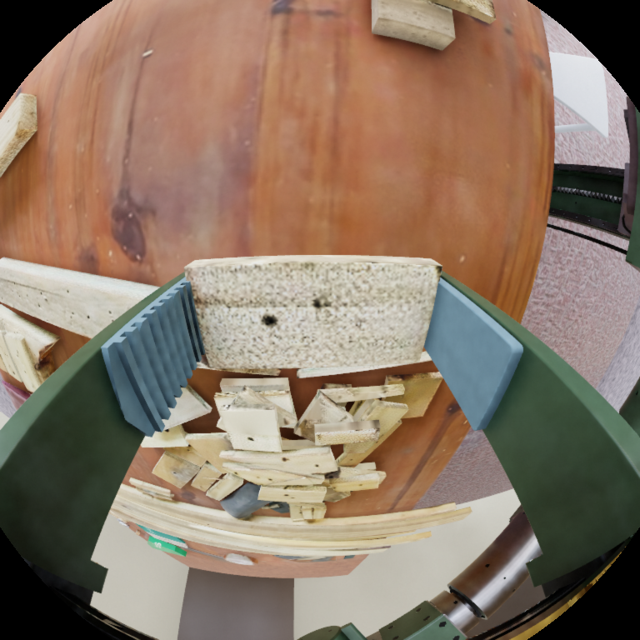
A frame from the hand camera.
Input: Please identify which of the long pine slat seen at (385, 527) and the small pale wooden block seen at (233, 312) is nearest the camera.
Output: the small pale wooden block
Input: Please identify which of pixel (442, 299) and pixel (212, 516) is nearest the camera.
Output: pixel (442, 299)
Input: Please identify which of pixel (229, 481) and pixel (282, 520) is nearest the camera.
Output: pixel (229, 481)
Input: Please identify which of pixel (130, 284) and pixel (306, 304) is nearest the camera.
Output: pixel (306, 304)
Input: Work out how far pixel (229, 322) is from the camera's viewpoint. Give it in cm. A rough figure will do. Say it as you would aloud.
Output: seven centimetres
